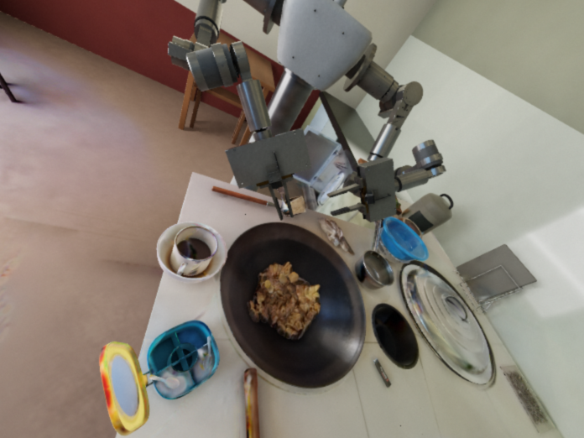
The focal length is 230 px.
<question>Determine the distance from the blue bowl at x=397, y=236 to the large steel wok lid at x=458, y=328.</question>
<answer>The direct distance between the blue bowl at x=397, y=236 and the large steel wok lid at x=458, y=328 works out to 50.2 centimetres.</answer>
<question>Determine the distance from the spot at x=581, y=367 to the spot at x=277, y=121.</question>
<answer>The direct distance between the spot at x=581, y=367 and the spot at x=277, y=121 works out to 177.4 centimetres.</answer>
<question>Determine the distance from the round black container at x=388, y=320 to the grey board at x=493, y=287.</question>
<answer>The direct distance between the round black container at x=388, y=320 and the grey board at x=493, y=287 works out to 79.5 centimetres.</answer>
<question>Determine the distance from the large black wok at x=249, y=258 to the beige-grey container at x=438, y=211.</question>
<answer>The direct distance between the large black wok at x=249, y=258 and the beige-grey container at x=438, y=211 works out to 124.1 centimetres.</answer>
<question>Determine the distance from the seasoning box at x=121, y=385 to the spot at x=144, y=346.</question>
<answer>The direct distance between the seasoning box at x=121, y=385 and the spot at x=144, y=346 works out to 17.2 centimetres.</answer>
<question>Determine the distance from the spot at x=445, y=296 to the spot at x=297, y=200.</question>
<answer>The direct distance between the spot at x=445, y=296 and the spot at x=297, y=200 works out to 89.2 centimetres.</answer>
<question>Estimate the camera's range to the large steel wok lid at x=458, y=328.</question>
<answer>The range from the camera to the large steel wok lid at x=458, y=328 is 102.2 centimetres.</answer>
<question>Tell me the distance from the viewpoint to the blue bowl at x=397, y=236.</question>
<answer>The range from the camera to the blue bowl at x=397, y=236 is 128.4 centimetres.</answer>
